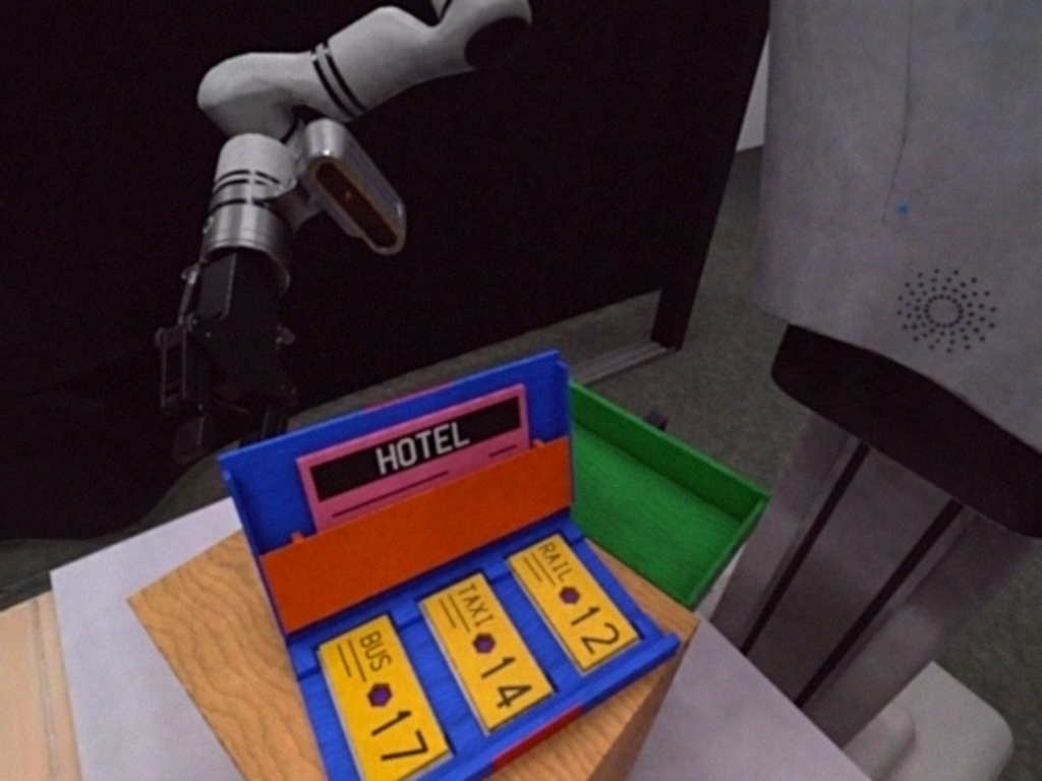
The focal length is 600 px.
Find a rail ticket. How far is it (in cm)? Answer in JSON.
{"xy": [547, 575], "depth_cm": 34.4}
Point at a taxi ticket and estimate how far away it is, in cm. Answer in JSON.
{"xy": [460, 612], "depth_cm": 32.3}
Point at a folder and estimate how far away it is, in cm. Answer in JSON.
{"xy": [259, 479], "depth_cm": 26.7}
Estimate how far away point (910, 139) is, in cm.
25.2
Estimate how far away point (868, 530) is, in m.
0.536
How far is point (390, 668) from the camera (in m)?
0.298
